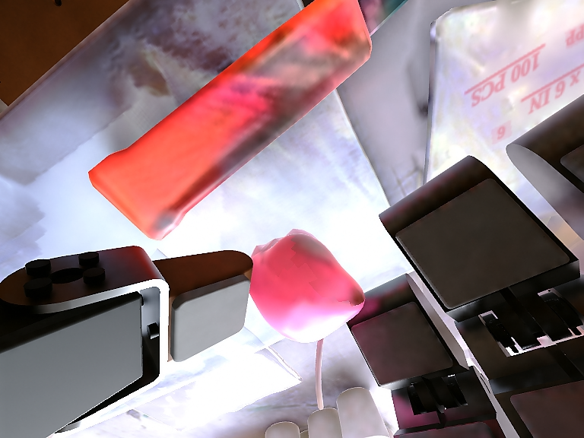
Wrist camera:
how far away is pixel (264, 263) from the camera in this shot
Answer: 84 mm
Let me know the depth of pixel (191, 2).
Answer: 86 mm
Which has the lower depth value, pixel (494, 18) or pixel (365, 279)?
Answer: pixel (494, 18)
